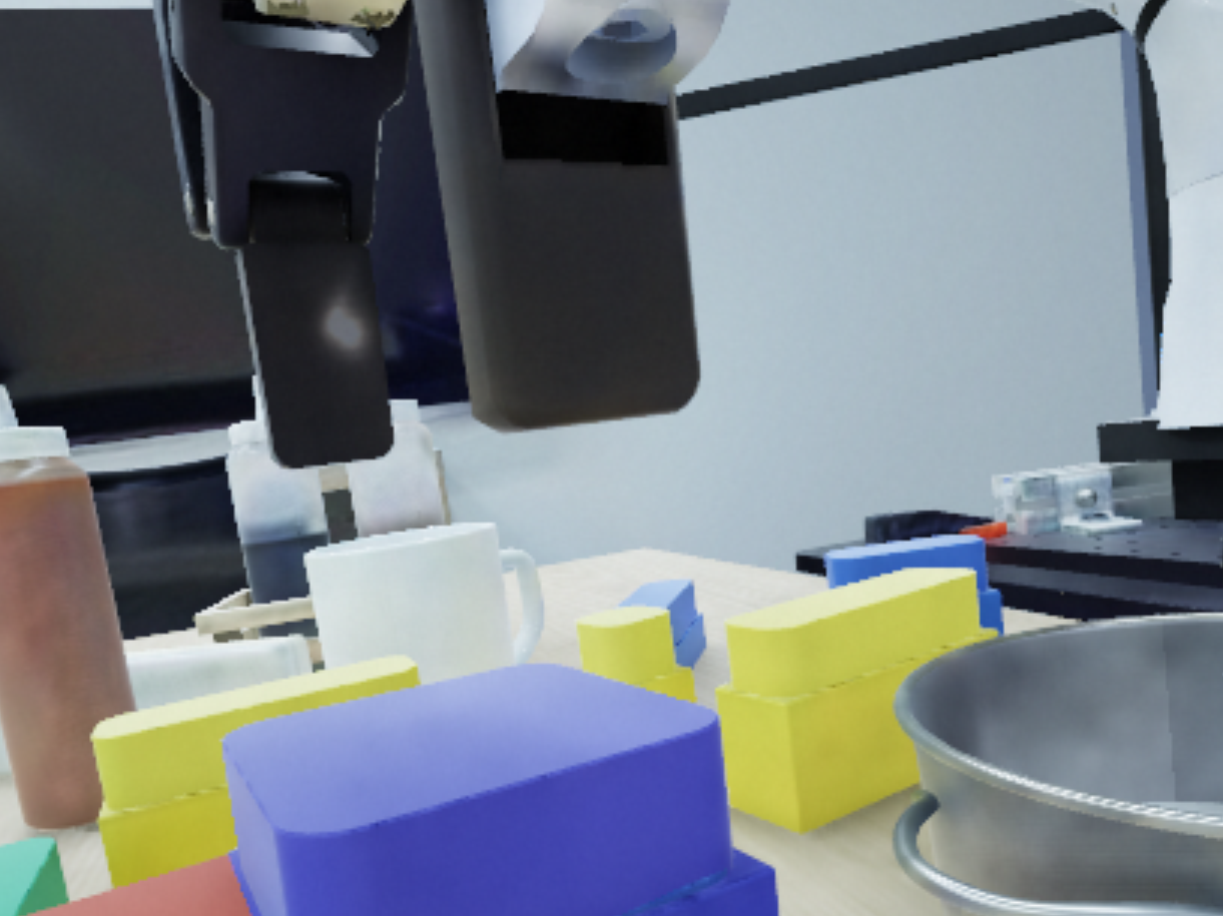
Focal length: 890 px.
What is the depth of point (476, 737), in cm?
12.2
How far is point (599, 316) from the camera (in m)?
0.077
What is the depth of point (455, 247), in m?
0.075
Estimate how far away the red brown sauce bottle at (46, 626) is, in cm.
33.7
